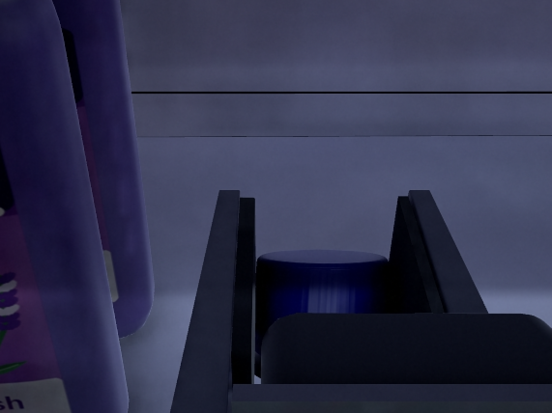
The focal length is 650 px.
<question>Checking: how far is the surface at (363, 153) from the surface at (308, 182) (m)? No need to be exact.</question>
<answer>0.06 metres</answer>
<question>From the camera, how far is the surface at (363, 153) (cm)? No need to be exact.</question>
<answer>51 centimetres</answer>
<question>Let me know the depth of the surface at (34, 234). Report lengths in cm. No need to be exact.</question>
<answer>21 centimetres</answer>
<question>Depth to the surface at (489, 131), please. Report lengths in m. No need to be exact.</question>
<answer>0.53 metres</answer>
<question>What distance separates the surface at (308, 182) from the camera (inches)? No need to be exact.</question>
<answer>19 inches</answer>
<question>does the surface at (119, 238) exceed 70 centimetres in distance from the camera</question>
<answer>nope</answer>
